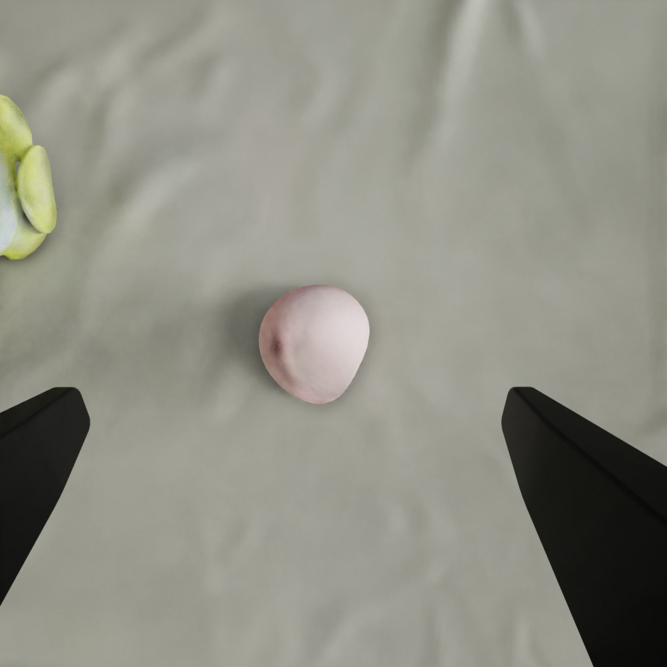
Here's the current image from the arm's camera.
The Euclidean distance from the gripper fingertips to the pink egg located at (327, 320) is 138 mm.
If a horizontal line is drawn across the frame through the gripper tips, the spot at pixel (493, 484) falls below it.
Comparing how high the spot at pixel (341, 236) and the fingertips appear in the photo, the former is higher.
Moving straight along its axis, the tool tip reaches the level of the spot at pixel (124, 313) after 178 mm.
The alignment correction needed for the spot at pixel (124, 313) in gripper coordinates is 130 mm left and 67 mm down.
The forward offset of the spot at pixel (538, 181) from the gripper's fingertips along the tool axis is 240 mm.
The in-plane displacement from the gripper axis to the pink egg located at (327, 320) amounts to 5 mm right and 47 mm down.
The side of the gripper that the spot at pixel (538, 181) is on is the right.
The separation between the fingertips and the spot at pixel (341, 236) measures 215 mm.
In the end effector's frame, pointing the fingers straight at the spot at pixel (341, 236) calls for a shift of 13 mm right and 25 mm down.
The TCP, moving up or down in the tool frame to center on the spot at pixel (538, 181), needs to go 7 mm up.
